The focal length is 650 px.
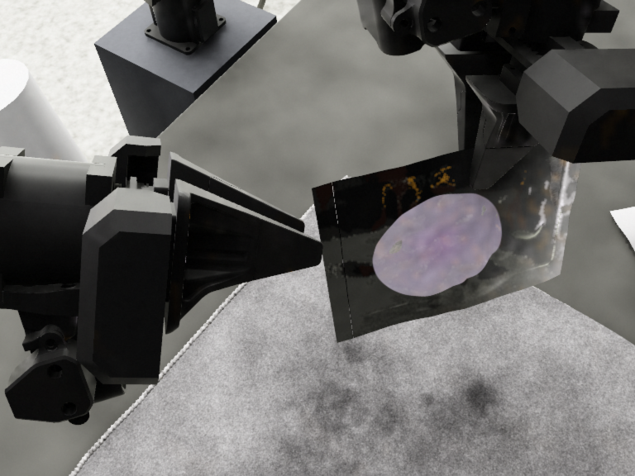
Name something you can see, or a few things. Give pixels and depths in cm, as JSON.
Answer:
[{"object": "dark grey packet", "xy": [429, 270], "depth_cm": 40.0}]

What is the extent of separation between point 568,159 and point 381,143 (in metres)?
0.358

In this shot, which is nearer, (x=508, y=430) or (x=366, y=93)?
(x=508, y=430)

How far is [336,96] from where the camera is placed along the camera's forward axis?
630 millimetres

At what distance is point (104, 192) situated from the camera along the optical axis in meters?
0.263

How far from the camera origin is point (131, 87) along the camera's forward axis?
0.709 meters

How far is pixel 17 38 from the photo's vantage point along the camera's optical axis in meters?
1.836

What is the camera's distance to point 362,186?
34.5 cm

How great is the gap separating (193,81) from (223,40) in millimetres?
67

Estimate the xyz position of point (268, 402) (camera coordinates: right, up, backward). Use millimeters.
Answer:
(-35, -117, -460)

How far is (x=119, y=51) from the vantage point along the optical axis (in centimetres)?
67.8

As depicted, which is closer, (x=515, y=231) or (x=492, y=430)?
(x=515, y=231)

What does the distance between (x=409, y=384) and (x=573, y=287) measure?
0.506 feet

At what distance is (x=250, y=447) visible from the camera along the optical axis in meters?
0.443

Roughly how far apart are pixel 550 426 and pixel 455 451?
0.068 m

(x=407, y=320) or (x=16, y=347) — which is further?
(x=16, y=347)

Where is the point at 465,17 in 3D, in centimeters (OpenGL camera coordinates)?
(5.7, 8.4, -25.1)

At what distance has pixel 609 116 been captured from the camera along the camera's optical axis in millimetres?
233
